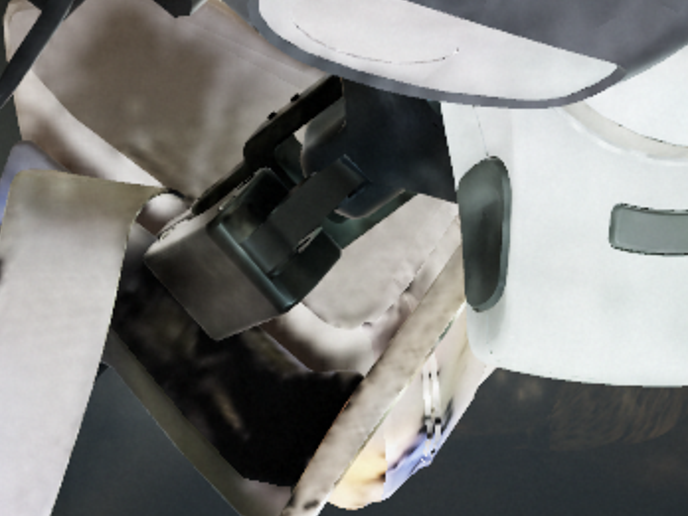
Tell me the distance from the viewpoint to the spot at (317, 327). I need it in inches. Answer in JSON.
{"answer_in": 45.7}

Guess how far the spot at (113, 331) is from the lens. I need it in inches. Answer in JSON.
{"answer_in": 45.9}

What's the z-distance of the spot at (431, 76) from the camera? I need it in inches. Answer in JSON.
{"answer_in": 36.6}

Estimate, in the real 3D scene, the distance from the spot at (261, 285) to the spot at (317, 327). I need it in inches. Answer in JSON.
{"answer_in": 3.1}

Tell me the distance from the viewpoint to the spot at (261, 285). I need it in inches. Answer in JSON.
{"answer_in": 42.6}

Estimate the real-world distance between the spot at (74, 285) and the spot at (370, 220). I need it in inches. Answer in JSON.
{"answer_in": 2.8}

